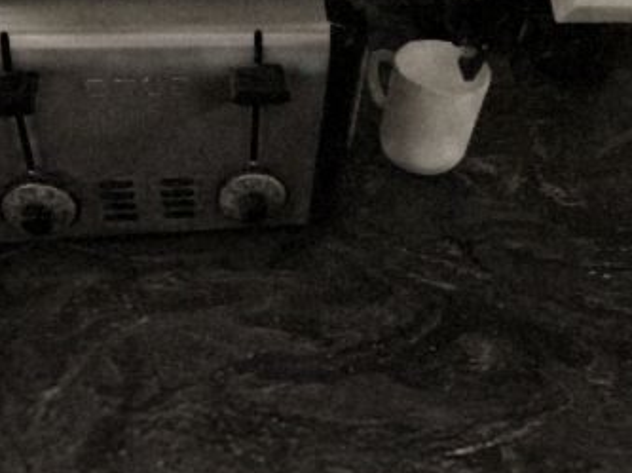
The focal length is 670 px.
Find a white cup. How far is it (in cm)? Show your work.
Location: (420, 71)
Opposite edges: (421, 40), (448, 168)
Span in pixels = √((448 − 421)² + (168 − 40)²) = 131 px
Actual span ≈ 11.1 cm
Depth = focal length × actual span / span in pixels = 670 × 11.1 / 131 = 56.8 cm
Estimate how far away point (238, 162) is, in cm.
44.3
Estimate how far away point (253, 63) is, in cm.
39.4
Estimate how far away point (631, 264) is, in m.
0.512
